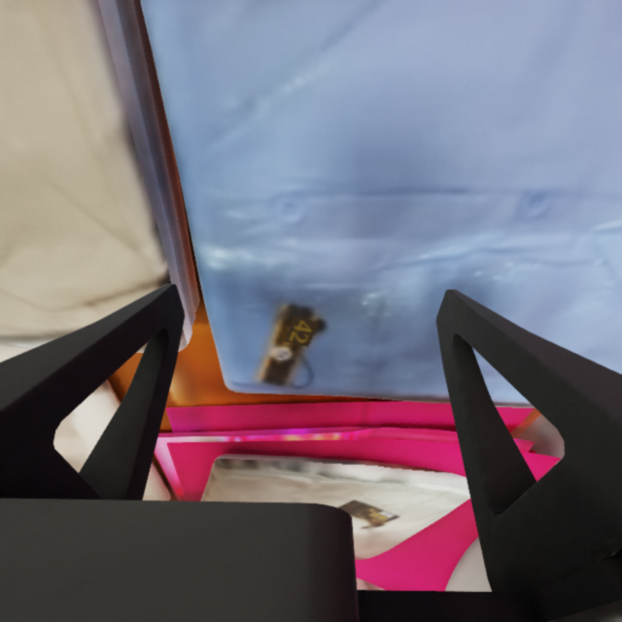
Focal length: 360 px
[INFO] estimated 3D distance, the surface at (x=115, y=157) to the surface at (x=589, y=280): 20 cm
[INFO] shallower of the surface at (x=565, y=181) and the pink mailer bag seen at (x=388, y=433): The surface at (x=565, y=181)
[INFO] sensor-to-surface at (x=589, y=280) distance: 16 cm
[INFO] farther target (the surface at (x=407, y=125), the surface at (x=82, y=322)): The surface at (x=82, y=322)
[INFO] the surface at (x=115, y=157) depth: 12 cm
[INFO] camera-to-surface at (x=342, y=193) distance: 14 cm
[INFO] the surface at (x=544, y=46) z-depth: 11 cm
